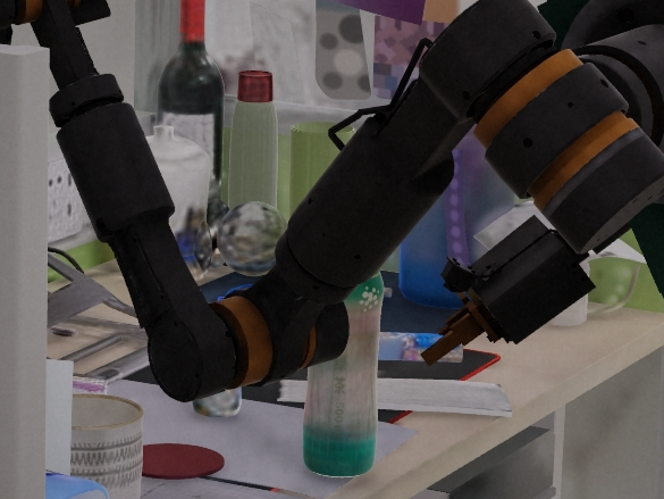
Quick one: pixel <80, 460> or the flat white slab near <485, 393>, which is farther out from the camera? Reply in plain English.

The flat white slab near <485, 393> lies farther out.

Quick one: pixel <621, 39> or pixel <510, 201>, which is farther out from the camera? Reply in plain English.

Pixel <510, 201> lies farther out.

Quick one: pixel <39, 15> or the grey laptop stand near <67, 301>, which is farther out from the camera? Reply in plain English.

The grey laptop stand near <67, 301> lies farther out.

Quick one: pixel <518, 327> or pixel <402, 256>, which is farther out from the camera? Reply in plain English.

Pixel <402, 256> lies farther out.

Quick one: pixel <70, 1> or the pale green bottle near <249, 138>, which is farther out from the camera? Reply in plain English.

The pale green bottle near <249, 138> lies farther out.

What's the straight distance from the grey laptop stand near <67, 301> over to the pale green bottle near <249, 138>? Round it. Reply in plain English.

Best guess: 0.4 meters.

